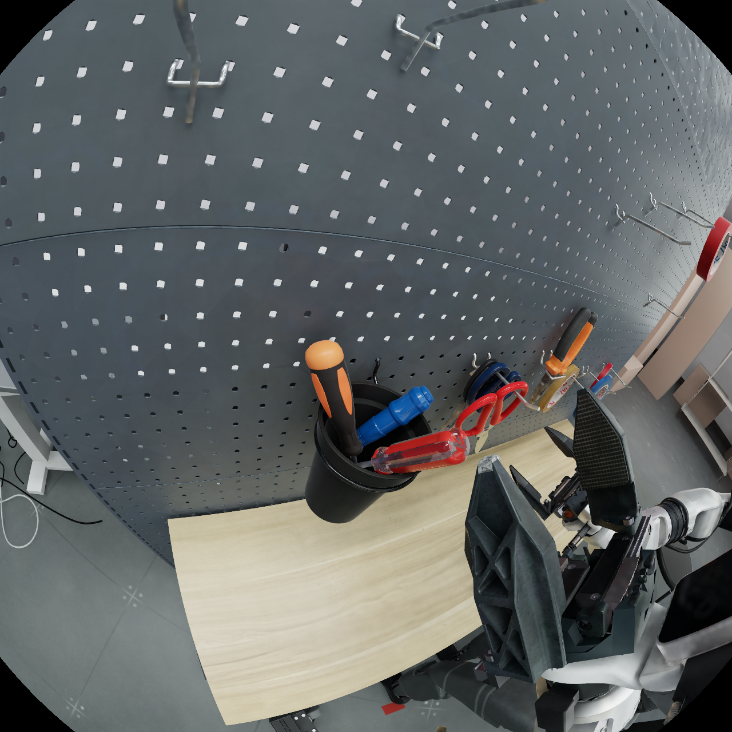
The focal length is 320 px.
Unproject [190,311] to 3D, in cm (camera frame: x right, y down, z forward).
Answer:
(-11.2, -3.5, 18.4)

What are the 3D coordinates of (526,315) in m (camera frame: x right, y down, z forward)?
(0.182, -0.057, 0.331)

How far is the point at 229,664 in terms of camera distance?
0.248m

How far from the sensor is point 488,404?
0.311 meters

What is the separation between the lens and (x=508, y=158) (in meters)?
0.179

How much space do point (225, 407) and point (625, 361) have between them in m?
0.970

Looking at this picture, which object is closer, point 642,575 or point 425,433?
point 642,575

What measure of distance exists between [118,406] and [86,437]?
0.065 meters

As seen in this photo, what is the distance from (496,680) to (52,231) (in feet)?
0.931

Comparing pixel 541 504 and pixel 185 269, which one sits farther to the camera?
pixel 541 504

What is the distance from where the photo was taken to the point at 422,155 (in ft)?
0.536

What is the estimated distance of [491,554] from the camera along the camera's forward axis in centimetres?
7.3

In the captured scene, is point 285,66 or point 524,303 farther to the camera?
point 524,303

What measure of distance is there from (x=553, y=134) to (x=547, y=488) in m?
0.680

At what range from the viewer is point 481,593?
72mm

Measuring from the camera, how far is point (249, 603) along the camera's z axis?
32.0 cm

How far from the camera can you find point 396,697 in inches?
22.41
